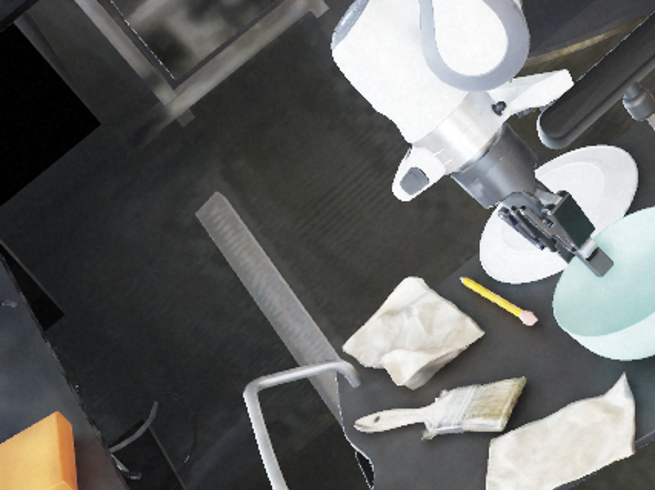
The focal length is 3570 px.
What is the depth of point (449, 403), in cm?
357.1
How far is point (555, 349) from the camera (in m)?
3.556
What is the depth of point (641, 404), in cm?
341.2
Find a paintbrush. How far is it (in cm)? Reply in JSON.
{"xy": [438, 418], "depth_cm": 356.4}
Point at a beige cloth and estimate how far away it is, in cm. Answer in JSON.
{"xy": [600, 426], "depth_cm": 341.8}
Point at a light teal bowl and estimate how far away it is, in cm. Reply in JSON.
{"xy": [643, 315], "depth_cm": 350.5}
